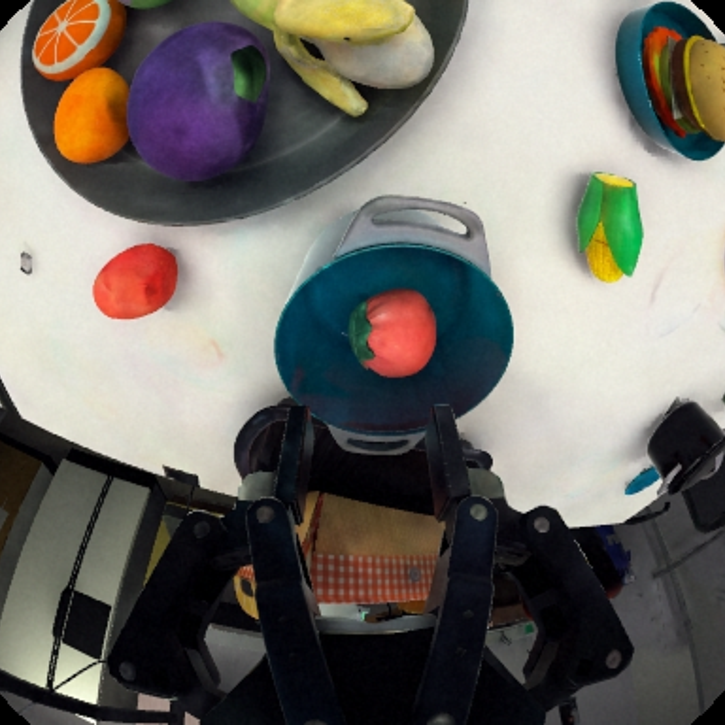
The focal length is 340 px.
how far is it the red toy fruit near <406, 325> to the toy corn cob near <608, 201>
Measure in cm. Around 14.5 centimeters.
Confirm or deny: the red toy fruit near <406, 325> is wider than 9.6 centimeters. No.
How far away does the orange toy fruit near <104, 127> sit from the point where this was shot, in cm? Around 10.7 centimeters.
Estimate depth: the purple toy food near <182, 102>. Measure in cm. Around 9.3 centimeters.
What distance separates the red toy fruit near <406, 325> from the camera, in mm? Around 186 millimeters.
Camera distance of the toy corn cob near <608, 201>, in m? Around 0.143 meters.
